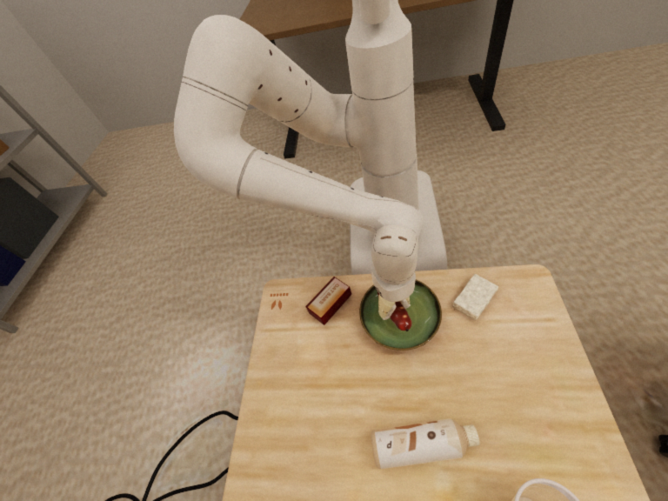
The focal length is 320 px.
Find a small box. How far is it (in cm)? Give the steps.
Location: (331, 301)
Endpoints: (314, 317), (344, 283)
Apparent size = √((344 − 314)² + (317 − 283)²) = 45 px
Physical size ≈ 12.3 cm
Distance = focal length × physical size / apparent size = 320 × 12.3 / 45 = 87.5 cm
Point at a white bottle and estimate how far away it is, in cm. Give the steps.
Location: (435, 444)
Endpoints: (372, 450), (466, 436)
Apparent size = √((466 − 372)² + (450 − 436)²) = 95 px
Physical size ≈ 18.2 cm
Distance = focal length × physical size / apparent size = 320 × 18.2 / 95 = 61.3 cm
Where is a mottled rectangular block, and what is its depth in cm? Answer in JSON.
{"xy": [469, 306], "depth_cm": 79.2}
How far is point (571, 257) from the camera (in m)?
1.341
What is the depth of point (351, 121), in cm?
78.1
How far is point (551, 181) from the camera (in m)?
1.610
